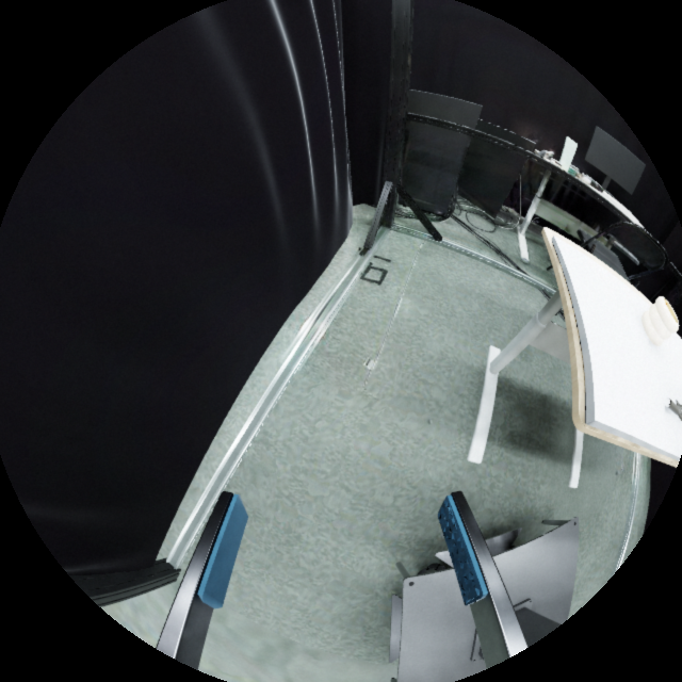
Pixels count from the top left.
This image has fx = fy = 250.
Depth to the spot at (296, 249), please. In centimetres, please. around 82.3 centimetres
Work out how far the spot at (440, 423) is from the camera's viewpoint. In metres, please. around 0.829 metres
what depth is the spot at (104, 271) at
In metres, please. around 0.259 metres
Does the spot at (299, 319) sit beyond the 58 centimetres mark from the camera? yep
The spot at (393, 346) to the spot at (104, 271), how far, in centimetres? around 96.5 centimetres
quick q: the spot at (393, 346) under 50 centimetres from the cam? nope
